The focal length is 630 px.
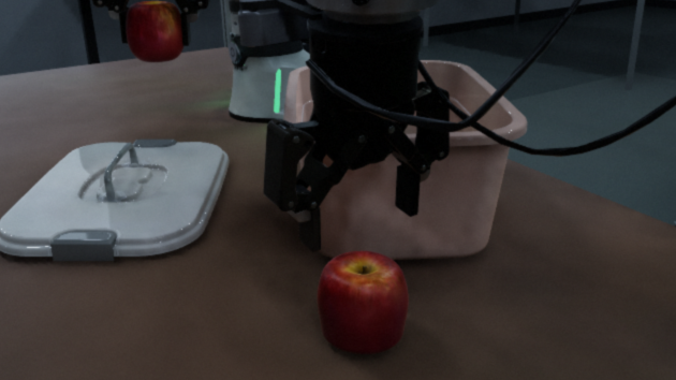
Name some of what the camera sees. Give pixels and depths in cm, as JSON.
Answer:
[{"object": "apple", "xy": [372, 283], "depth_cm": 49.2}]

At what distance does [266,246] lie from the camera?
0.689 m

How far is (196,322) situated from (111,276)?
132mm

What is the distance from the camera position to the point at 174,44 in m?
0.719

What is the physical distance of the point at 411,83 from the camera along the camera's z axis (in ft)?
1.371

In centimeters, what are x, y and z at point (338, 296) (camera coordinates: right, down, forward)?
(0.0, 8.3, 49.4)

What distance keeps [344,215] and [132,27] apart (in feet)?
1.082

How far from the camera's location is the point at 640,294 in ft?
1.948

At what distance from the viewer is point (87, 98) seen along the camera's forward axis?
129.1cm

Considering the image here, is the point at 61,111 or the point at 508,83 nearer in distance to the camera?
the point at 508,83

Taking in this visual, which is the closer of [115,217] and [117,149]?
[115,217]

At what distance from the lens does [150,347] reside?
1.736 ft

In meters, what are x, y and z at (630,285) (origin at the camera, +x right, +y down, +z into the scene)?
(0.276, 0.089, 0.609)

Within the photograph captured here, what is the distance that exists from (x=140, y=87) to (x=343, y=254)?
98.4 cm

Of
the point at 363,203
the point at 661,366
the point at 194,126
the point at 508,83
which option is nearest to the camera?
the point at 508,83

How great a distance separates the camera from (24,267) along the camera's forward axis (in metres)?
0.654

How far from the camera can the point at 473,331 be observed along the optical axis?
1.792 ft

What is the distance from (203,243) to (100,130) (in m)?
0.499
